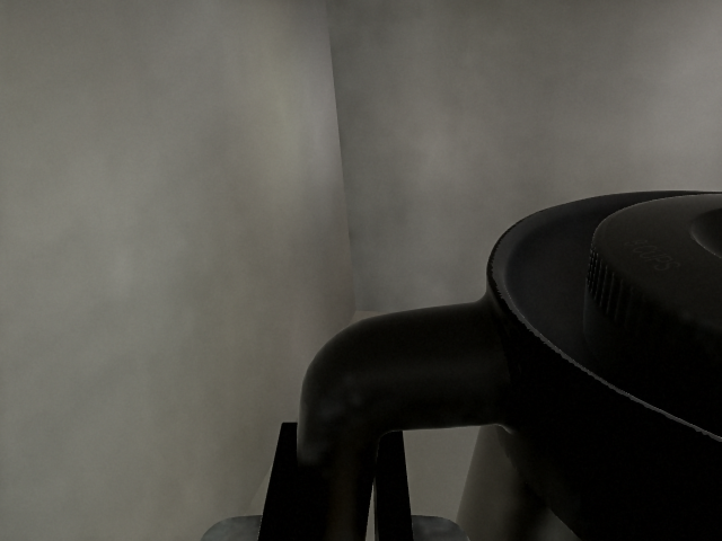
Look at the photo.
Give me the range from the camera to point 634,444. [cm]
Roughly 8.1 cm.
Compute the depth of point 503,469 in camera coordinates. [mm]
Roughly 124 mm.
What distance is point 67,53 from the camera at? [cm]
Roughly 17.4 cm.
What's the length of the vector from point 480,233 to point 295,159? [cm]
Roughly 16.9 cm.
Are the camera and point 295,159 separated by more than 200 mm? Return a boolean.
True
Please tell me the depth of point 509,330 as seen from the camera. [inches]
Roughly 4.1 in.
